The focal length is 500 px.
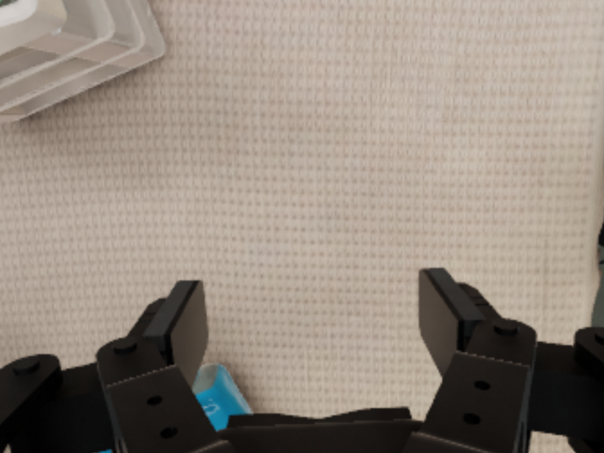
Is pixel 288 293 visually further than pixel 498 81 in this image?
Yes

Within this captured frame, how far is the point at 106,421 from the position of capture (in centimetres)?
10.6

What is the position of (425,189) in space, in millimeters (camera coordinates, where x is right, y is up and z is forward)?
(111, 34, 456)

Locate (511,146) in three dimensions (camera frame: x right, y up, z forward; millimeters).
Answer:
(186, 72, 447)

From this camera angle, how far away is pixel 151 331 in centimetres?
11.9

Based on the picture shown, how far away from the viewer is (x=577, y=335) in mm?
105

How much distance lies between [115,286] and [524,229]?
384 mm

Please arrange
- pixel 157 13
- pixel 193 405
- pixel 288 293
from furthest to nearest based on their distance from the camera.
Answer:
1. pixel 288 293
2. pixel 157 13
3. pixel 193 405

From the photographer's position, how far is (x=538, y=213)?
46.2cm

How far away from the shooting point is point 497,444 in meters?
0.07

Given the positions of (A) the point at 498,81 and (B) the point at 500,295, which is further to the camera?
(B) the point at 500,295

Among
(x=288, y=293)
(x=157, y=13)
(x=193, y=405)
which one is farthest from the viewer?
(x=288, y=293)

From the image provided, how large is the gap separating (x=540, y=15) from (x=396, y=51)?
12.3 cm

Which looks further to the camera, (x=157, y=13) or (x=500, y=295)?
(x=500, y=295)

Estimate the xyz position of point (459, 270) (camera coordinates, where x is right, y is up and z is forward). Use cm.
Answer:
(14.6, -4.0, 47.5)

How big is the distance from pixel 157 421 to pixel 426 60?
41.2 cm

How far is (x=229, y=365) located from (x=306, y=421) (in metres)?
0.43

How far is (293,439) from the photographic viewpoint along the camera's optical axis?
8.1 centimetres

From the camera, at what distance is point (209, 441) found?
0.238 ft

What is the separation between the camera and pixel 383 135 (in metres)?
0.44

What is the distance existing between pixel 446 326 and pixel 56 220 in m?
0.43

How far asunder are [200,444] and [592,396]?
3.00 inches

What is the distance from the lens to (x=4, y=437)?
88mm
